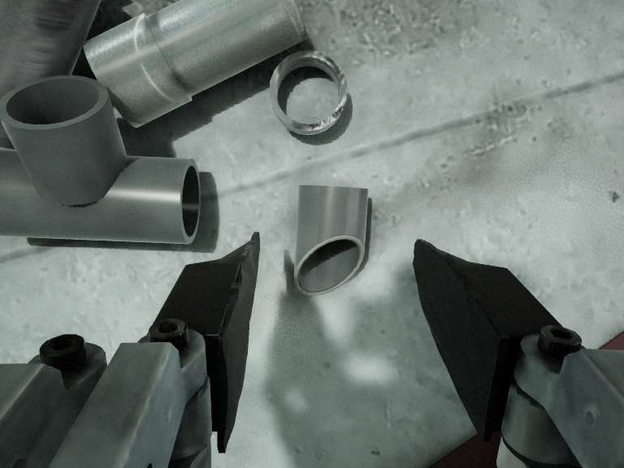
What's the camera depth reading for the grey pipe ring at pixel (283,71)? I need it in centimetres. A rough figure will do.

approximately 15 cm

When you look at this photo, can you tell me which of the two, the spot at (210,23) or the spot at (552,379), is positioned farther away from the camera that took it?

the spot at (210,23)

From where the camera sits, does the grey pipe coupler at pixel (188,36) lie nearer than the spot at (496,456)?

yes

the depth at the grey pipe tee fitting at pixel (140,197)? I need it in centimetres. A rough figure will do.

approximately 13 cm

